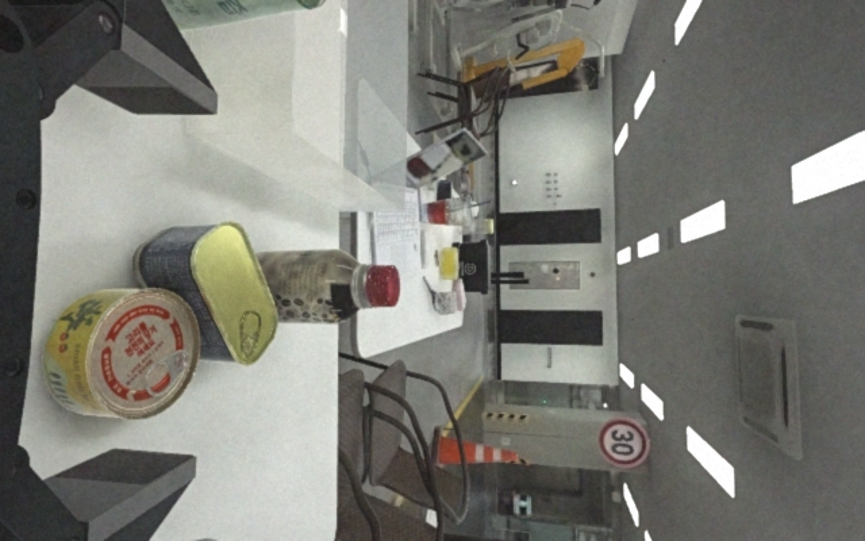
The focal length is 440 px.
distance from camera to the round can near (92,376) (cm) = 22.5
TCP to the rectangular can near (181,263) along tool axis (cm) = 10.8
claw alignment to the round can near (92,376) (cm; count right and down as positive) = -10.2, +4.7
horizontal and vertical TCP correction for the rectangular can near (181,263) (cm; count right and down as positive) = -8.6, -1.3
